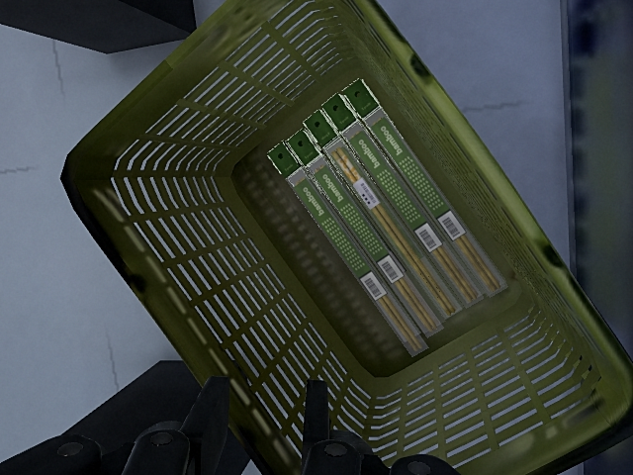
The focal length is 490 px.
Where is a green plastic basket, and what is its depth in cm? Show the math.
Pixel: (451, 152)
Opposite edges: (198, 382), (500, 167)
Span in pixels = sqrt((500 - 198)^2 + (382 - 167)^2) = 371 px
Physical span ≈ 29.8 cm
Depth = focal length * physical span / span in pixels = 490 * 29.8 / 371 = 39.4 cm
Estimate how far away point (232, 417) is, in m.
0.421
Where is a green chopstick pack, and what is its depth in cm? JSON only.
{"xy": [358, 271], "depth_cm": 59.4}
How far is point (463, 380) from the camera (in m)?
0.519
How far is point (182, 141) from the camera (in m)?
0.492
